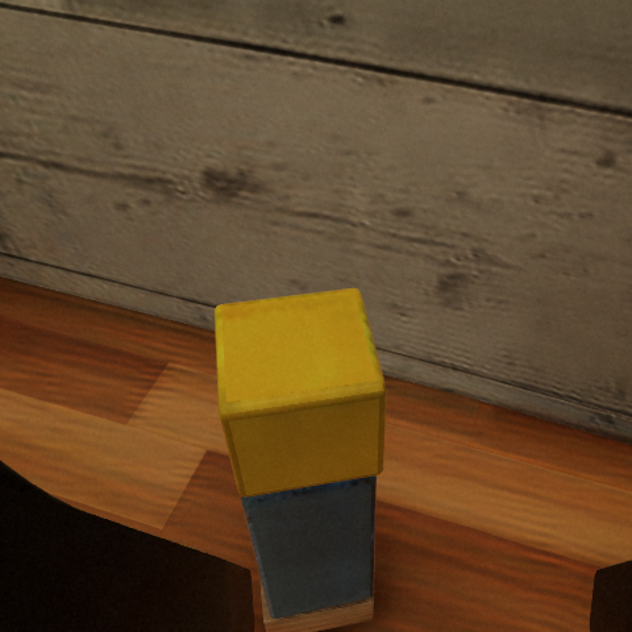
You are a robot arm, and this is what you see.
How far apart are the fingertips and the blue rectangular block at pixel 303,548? Measured at the fingertips, my distance to the blue rectangular block at pixel 303,548 is 5.3 centimetres.
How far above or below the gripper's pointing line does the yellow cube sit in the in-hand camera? The vertical component of the yellow cube's offset from the gripper axis, in the wrist image, is 1.5 centimetres up.
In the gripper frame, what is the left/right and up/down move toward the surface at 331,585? In gripper coordinates, pointing the fingers straight at the surface at 331,585 calls for a shift of 2.0 centimetres left and 4.1 centimetres down.
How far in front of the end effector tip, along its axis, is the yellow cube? Ignoring sideways offset, the yellow cube is ahead of the fingertips along the approach axis by 2.4 centimetres.
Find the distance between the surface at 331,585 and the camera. Looking through the camera, the surface at 331,585 is about 17.2 centimetres away.
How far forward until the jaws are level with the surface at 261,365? The axial distance from the jaws to the surface at 261,365 is 2.6 centimetres.
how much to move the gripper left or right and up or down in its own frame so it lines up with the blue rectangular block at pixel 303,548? To line the gripper up with the blue rectangular block at pixel 303,548 in its own frame, it should move 2.5 centimetres left and 2.2 centimetres down.
